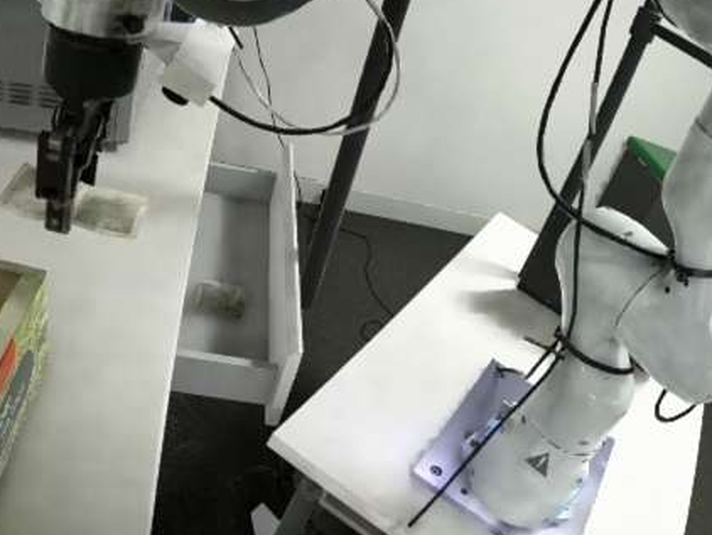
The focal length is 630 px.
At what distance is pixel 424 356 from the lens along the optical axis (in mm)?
993

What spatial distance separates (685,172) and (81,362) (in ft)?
2.03

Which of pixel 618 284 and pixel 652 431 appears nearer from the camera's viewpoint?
pixel 618 284

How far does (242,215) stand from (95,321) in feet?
2.04

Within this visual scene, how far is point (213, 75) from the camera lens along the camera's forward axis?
39.7cm

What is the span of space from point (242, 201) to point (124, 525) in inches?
34.87

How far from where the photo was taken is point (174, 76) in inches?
15.06

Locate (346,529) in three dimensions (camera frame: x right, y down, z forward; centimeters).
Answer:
(-1.3, 57.8, 131.3)

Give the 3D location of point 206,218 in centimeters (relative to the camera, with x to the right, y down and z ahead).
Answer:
(-29.0, -9.6, 120.0)

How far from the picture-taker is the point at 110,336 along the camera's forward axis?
63.8cm

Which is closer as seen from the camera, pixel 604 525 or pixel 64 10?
pixel 64 10

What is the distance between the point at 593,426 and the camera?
0.67 meters

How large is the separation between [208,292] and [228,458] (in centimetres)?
75.6

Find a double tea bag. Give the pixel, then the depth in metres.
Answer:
(125,216), 0.498 metres

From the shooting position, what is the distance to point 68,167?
40.6 centimetres

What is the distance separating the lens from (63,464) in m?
0.50

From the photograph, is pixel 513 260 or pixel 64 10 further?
pixel 513 260

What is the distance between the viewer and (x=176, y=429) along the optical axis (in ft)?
5.32
